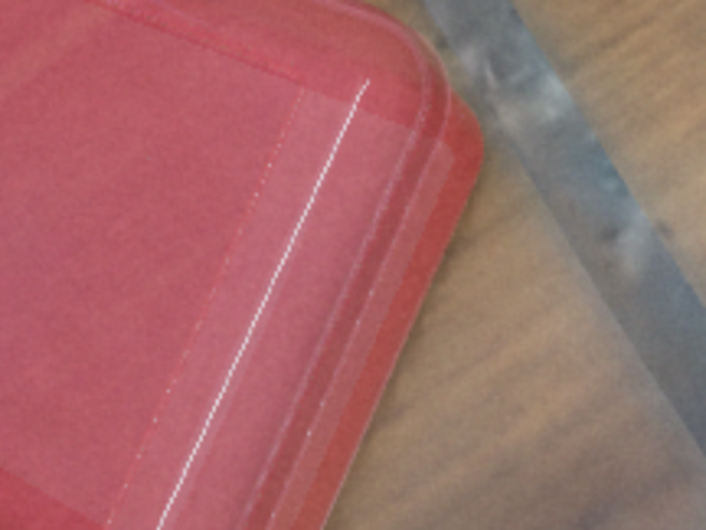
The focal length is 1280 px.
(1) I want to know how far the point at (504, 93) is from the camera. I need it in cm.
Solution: 25.0 cm
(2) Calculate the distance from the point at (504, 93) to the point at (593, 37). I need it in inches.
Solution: 0.8 in
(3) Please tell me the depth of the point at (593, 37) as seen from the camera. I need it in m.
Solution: 0.245 m
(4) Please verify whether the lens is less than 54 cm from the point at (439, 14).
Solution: yes
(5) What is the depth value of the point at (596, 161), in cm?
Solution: 24.1 cm
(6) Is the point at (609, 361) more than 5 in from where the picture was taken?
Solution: yes
